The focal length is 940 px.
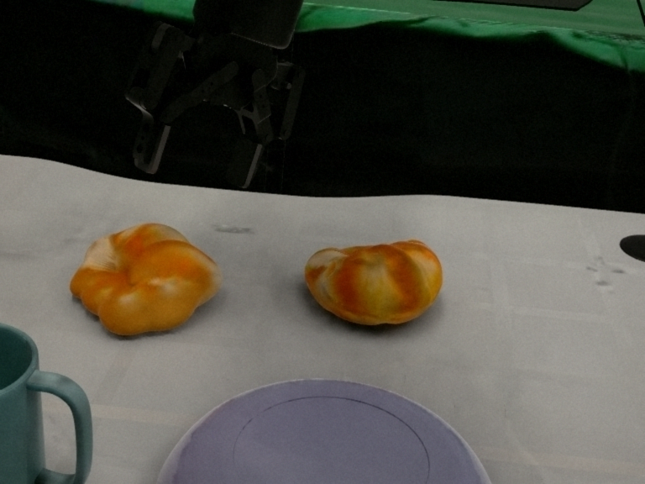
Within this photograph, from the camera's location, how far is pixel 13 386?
1.485ft

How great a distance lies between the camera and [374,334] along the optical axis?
2.302 ft

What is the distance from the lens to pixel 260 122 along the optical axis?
72.9cm

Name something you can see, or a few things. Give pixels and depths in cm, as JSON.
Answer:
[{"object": "orange striped bread", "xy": [378, 294], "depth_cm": 68.7}]

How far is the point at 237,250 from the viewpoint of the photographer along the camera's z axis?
31.79 inches

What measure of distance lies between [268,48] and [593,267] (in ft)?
1.133

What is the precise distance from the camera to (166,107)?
66.1cm

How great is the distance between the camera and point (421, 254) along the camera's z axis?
2.354 feet

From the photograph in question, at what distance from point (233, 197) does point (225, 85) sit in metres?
0.226

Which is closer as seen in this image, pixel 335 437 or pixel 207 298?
pixel 335 437

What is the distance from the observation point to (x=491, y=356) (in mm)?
686

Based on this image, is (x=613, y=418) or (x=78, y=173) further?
(x=78, y=173)

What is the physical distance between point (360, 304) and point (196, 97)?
7.48 inches

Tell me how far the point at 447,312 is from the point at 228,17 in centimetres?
28.0

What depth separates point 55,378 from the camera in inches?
18.29

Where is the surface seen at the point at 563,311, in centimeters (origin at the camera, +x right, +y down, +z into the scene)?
(19.2, 5.5, 75.2)

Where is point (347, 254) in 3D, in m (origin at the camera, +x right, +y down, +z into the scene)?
(0.020, 0.010, 0.755)

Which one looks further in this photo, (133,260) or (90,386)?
(133,260)
